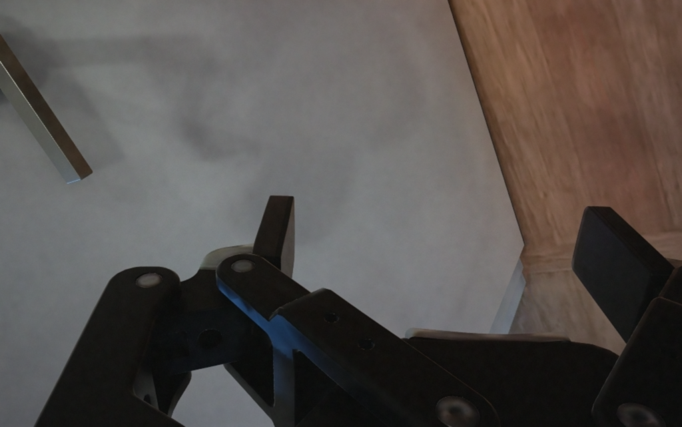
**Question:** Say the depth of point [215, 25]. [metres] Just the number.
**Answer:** 0.570

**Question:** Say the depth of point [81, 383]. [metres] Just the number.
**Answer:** 0.082

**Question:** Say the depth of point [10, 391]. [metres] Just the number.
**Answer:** 0.375

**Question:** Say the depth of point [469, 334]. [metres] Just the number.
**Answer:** 0.101

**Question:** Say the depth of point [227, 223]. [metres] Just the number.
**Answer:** 0.551

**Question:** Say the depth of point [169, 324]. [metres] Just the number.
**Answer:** 0.108

